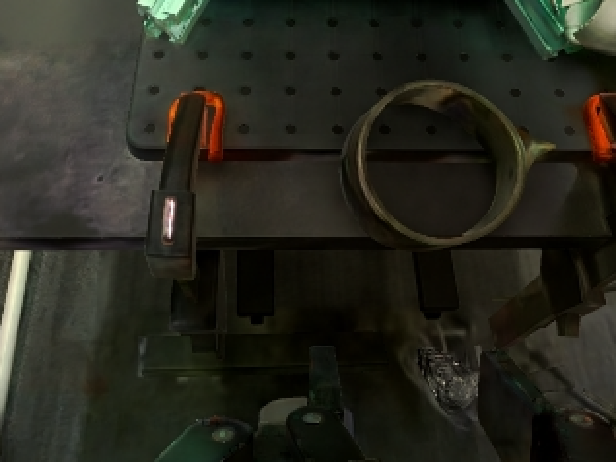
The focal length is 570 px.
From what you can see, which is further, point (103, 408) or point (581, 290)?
point (103, 408)

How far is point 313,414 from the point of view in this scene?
0.123 meters

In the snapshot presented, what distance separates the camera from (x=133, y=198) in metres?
0.297

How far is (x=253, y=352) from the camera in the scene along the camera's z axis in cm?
101.0

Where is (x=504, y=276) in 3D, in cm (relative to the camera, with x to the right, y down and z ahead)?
(40.5, 9.2, 118.7)

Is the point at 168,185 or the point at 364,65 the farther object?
the point at 364,65

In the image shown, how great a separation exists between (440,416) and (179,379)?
48.9cm

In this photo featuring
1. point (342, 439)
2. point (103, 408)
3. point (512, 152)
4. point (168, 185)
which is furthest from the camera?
point (103, 408)

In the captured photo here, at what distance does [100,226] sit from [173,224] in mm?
69

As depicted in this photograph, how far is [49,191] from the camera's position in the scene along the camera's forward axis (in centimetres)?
29.7

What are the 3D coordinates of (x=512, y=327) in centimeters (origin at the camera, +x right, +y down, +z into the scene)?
(15.7, 7.3, 44.4)

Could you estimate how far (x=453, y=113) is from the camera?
300 mm

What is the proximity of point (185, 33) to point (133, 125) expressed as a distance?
0.211ft

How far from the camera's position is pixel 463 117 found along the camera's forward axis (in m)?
0.297

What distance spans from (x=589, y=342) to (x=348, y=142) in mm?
1036

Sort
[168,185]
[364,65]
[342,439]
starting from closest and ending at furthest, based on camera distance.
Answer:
[342,439] → [168,185] → [364,65]

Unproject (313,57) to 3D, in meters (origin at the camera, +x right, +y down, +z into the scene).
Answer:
(0.003, -0.101, 0.322)

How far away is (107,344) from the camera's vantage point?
1.104 m

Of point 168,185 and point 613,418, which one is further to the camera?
point 613,418

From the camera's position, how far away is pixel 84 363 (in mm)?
1088

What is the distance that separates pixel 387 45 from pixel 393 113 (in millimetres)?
48

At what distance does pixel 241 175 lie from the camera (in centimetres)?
30.5

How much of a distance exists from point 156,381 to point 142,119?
2.864 ft
